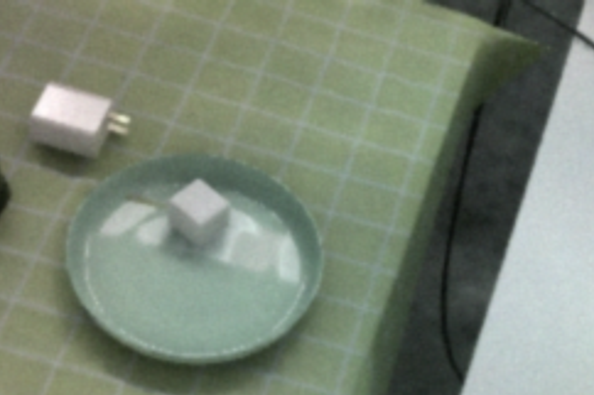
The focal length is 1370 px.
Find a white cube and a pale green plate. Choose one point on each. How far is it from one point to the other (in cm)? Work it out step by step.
White cube: at (192, 212), depth: about 100.0 cm
Pale green plate: at (173, 285), depth: about 99.7 cm
Gap across the image: about 5.6 cm
Depth gap = 100.0 - 99.7 = 0.3 cm
Straight-line distance = sqrt(gap across the image^2 + depth gap^2) = sqrt(5.6^2 + 0.3^2) = 5.6 cm
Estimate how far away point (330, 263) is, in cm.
103.7
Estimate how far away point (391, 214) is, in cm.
107.2
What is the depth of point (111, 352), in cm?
96.3
